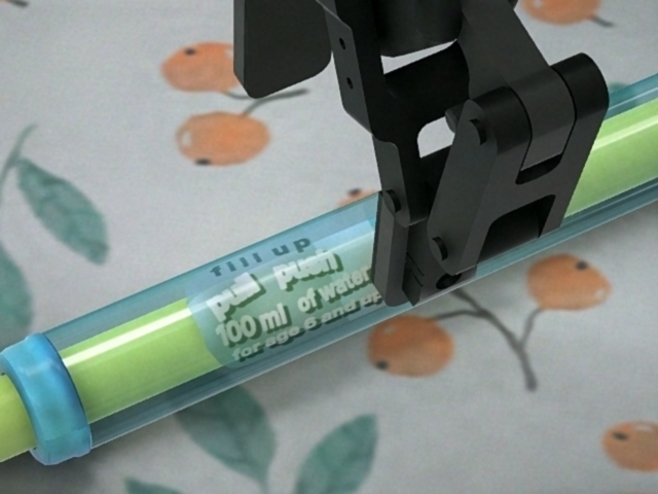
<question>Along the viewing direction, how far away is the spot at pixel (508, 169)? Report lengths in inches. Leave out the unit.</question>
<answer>19.3</answer>
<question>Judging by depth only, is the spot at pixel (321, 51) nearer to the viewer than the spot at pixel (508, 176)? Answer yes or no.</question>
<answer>no</answer>
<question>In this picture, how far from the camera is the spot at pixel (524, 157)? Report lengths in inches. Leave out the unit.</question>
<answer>19.3</answer>
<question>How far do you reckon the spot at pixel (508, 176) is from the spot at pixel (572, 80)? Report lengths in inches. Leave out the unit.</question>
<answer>0.9</answer>
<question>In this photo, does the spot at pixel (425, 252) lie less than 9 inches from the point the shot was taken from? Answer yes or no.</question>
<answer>no</answer>
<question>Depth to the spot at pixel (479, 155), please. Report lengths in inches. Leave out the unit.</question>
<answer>19.2</answer>
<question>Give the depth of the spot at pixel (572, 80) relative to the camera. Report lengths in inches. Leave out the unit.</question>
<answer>19.0</answer>
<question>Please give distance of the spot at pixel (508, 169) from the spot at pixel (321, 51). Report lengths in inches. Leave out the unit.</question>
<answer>5.0</answer>
